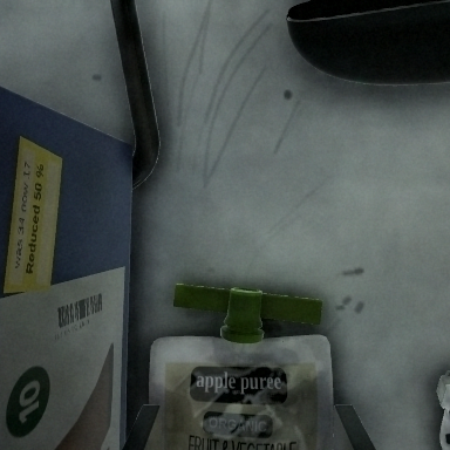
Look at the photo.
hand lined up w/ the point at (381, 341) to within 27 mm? nope
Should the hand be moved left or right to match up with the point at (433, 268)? right
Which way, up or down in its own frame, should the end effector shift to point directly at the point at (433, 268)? up
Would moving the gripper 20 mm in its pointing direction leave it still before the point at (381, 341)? nope
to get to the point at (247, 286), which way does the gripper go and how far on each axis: right: 1 mm; up: 51 mm; forward: 22 mm
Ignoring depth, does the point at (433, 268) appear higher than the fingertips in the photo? yep
